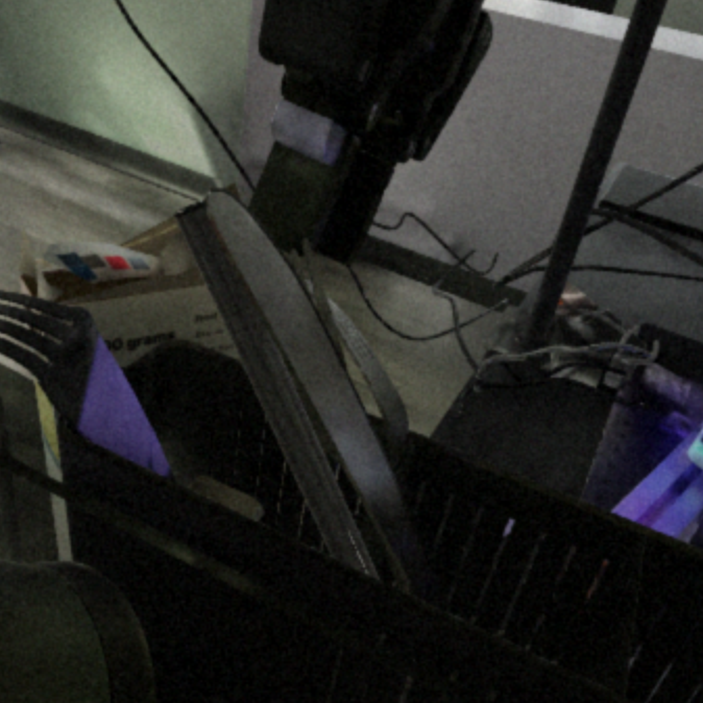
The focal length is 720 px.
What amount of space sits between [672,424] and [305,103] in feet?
2.070

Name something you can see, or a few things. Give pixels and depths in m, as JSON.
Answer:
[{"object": "table knife", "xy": [336, 407], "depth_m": 0.146}, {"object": "fork", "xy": [97, 389], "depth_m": 0.217}]

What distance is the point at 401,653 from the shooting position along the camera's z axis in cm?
18.4

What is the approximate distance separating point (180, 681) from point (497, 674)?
0.352 feet

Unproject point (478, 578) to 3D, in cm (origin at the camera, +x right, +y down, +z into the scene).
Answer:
(4.2, 7.6, 24.1)

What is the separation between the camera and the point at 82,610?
0.154m

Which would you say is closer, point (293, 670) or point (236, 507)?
point (293, 670)

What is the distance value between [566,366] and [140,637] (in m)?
0.643

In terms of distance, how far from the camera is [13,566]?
0.152m

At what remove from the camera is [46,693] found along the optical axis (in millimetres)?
131

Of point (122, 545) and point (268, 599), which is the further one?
point (122, 545)

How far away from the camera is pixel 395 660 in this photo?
17.9 centimetres

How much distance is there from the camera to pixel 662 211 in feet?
3.885

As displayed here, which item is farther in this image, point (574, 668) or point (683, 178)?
point (683, 178)

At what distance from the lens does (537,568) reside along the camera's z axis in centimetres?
22.9

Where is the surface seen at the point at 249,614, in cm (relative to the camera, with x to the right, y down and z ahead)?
(-2.9, 7.5, 20.4)

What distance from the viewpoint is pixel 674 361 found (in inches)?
31.80

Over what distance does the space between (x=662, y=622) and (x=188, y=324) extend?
0.190 m
